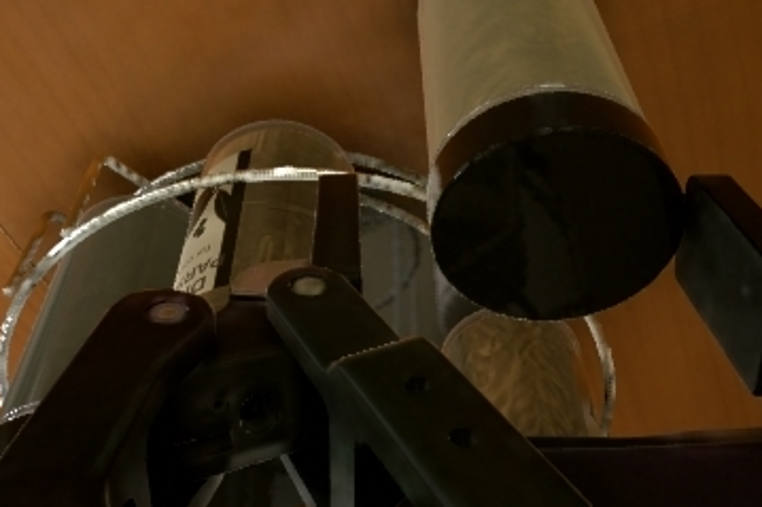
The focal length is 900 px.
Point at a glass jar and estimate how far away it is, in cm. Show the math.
Position in the image: (529, 35)
Edge pixels: (420, 61), (602, 22)
Size in the image = sqrt((602 - 420)**2 + (61 - 22)**2) = 186 px
True size ~ 4.0 cm
Distance = focal length * true size / size in the image = 900 * 4.0 / 186 = 19.4 cm
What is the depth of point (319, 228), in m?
0.143
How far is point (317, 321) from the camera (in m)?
0.114
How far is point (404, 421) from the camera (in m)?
0.089
